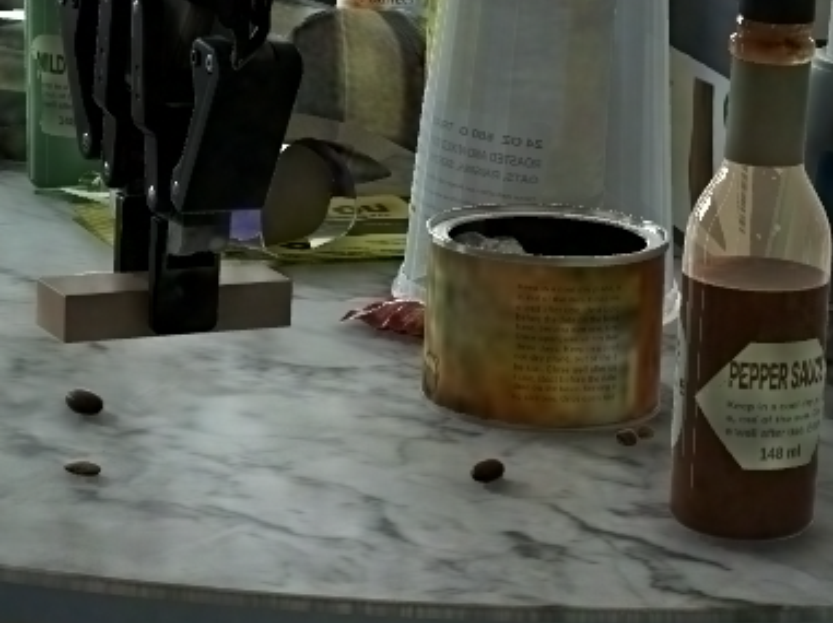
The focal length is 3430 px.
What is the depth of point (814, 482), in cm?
107.7
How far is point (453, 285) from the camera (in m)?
1.173
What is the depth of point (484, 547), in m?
1.047
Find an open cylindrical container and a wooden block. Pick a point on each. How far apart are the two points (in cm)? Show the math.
Open cylindrical container: at (573, 353), depth ≈ 116.7 cm
Wooden block: at (127, 298), depth ≈ 105.1 cm
Gap across the image ≈ 13.4 cm
Depth gap = 116.7 - 105.1 = 11.6 cm
Straight-line distance = √(gap across the image² + depth gap²) = √(13.4² + 11.6²) = 17.7 cm
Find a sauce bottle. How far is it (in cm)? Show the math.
Position in the image: (742, 307)
Edge pixels: (740, 541), (770, 24)
Size in pixels = √((770 - 740)² + (541 - 24)²) = 518 px
Actual size ≈ 16.1 cm
Distance = focal length · actual size / size in pixels = 3430 · 16.1 / 518 = 106.6 cm
